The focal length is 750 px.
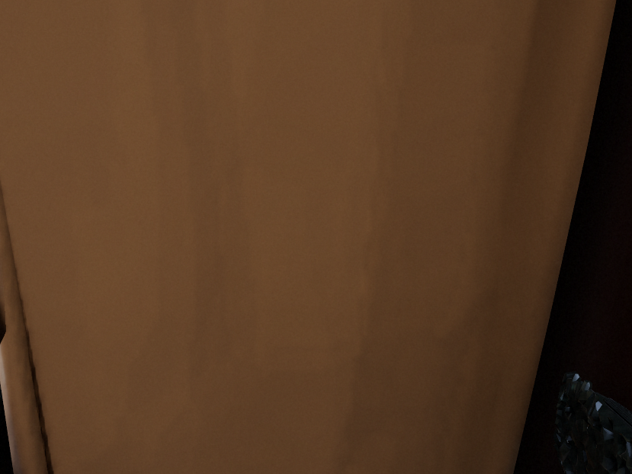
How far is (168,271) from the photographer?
9.9 cm

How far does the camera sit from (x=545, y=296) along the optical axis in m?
0.117

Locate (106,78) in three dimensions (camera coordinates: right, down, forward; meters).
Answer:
(-0.025, -0.019, 0.088)

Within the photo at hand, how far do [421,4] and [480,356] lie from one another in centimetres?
5.5

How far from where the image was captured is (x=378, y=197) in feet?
0.315

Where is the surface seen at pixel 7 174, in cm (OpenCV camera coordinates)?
(-3.9, -0.8, 9.5)

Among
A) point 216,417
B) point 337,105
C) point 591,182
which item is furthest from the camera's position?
point 591,182

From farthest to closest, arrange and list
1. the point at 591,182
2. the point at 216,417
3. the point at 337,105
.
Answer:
the point at 591,182 > the point at 216,417 > the point at 337,105

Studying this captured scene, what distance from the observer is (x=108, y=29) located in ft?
0.280

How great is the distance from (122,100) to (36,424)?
53 millimetres

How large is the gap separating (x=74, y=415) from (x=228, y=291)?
33mm

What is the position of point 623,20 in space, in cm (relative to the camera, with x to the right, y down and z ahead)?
(5.0, -3.5, 12.2)

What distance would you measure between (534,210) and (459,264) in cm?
1.4

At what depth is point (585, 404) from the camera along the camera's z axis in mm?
119

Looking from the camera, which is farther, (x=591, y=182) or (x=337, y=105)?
(x=591, y=182)

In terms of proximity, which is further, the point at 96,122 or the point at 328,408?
the point at 328,408

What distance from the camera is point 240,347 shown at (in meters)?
0.104

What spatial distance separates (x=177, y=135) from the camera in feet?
0.297

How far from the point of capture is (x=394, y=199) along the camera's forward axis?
0.316 ft

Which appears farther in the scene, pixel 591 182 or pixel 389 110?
pixel 591 182

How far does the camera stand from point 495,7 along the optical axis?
0.088m
